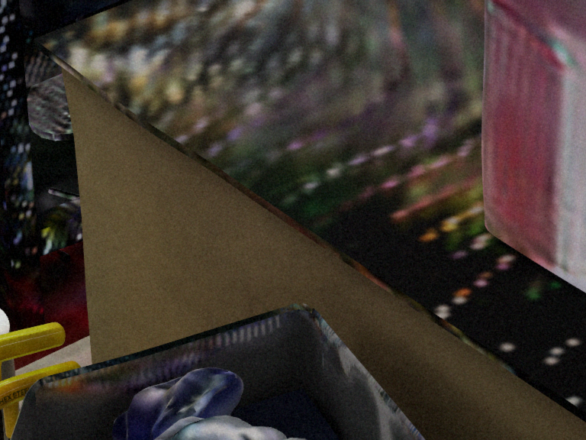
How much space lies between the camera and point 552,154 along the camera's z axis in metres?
2.05

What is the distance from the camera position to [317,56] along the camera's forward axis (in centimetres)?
237.6

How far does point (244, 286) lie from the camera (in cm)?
229.7

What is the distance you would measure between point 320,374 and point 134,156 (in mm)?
319

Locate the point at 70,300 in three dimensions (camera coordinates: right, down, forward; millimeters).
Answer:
(-318, 115, 4244)

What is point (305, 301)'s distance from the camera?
2230mm

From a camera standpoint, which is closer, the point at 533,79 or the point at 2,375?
the point at 533,79

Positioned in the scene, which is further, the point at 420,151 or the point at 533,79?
the point at 420,151

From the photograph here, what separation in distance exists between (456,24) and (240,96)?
0.21m

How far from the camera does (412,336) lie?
212.3 centimetres

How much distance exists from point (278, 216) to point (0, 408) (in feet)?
0.86

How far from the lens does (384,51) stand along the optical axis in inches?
93.81

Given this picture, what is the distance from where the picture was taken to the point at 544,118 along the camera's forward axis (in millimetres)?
2048

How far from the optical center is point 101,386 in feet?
6.82

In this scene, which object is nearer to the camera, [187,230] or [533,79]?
[533,79]

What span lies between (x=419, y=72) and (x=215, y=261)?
0.22 m

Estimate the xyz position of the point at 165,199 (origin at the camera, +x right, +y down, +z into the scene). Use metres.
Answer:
(-0.101, -0.016, 2.347)
